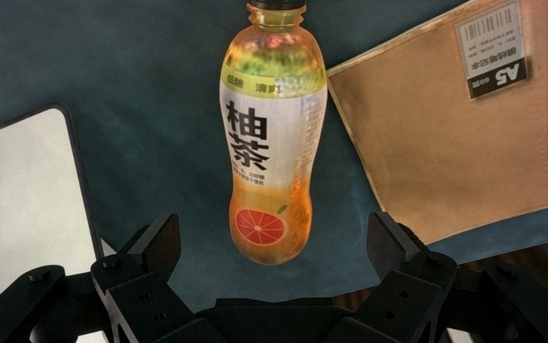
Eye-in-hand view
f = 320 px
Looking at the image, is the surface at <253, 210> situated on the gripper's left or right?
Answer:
left
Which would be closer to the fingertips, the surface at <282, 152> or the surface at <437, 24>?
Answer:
surface at <282, 152>
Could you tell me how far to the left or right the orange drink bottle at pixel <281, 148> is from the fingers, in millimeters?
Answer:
5 to the right
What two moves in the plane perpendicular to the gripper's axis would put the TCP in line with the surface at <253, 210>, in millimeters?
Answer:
14 to the left, then 23 down
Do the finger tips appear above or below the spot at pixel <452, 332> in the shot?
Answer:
above
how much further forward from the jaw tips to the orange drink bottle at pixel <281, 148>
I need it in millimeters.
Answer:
48
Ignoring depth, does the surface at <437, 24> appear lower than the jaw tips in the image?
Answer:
no
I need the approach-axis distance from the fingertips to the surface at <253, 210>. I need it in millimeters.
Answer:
73
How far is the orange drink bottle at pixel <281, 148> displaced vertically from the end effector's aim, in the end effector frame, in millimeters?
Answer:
27 up
